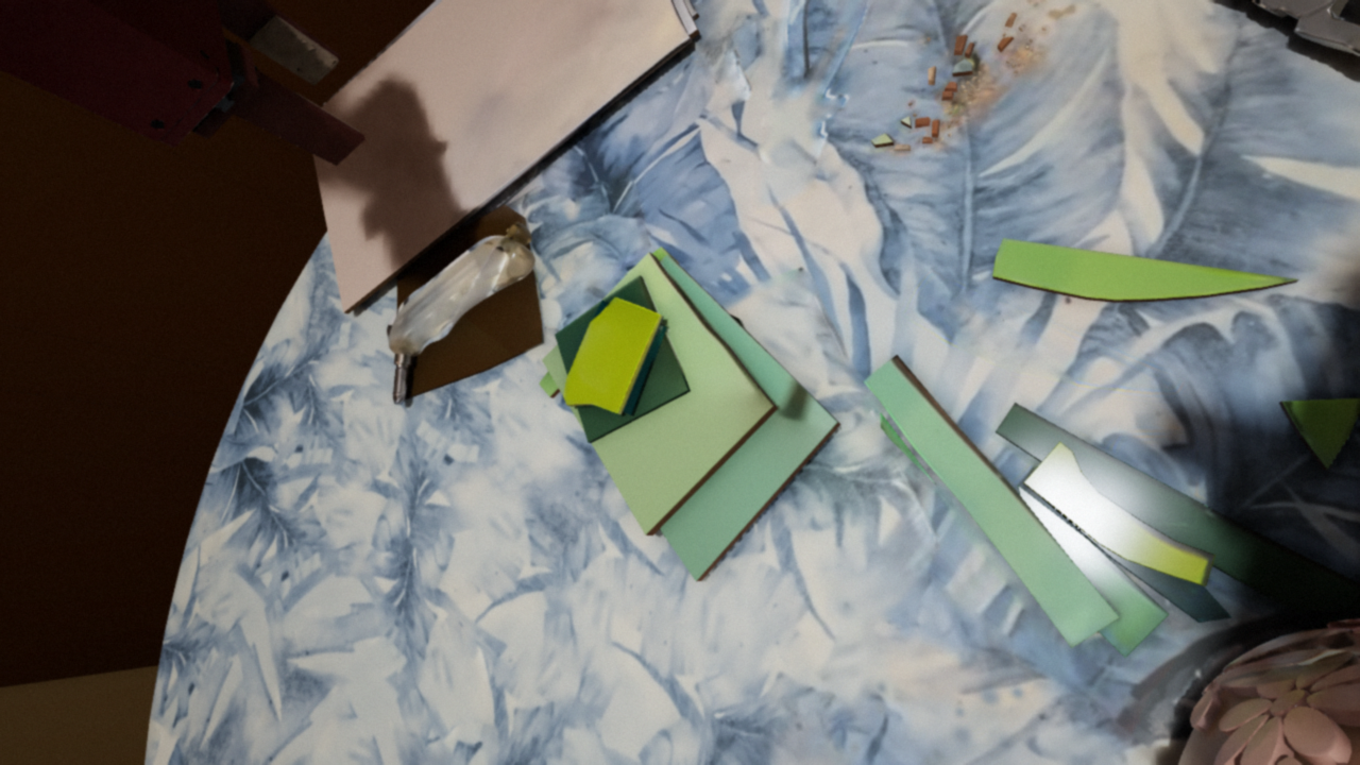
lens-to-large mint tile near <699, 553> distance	37.8cm.
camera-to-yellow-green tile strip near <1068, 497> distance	31.0cm.
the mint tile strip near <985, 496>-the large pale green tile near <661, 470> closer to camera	The mint tile strip.
